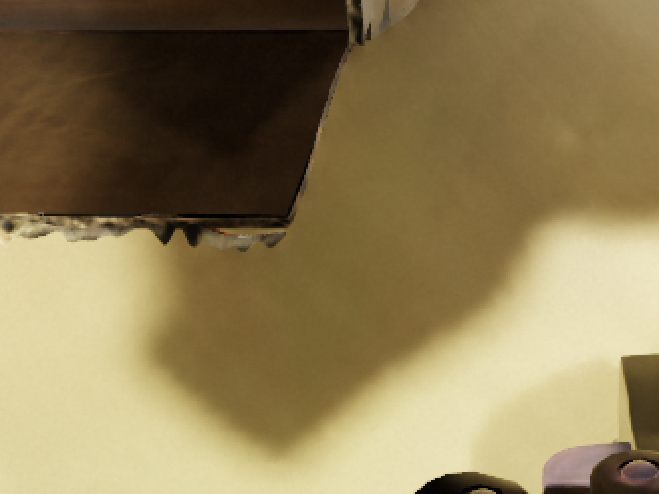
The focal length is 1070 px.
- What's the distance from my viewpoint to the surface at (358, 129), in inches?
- Looks like 15.8 in.
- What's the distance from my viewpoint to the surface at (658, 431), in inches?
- Looks like 5.3 in.
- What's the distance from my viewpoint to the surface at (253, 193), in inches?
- Looks like 7.6 in.
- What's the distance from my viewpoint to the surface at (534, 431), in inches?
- Looks like 16.7 in.
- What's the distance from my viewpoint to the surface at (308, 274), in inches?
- Looks like 16.6 in.
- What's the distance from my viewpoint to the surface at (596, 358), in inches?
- Looks like 16.2 in.
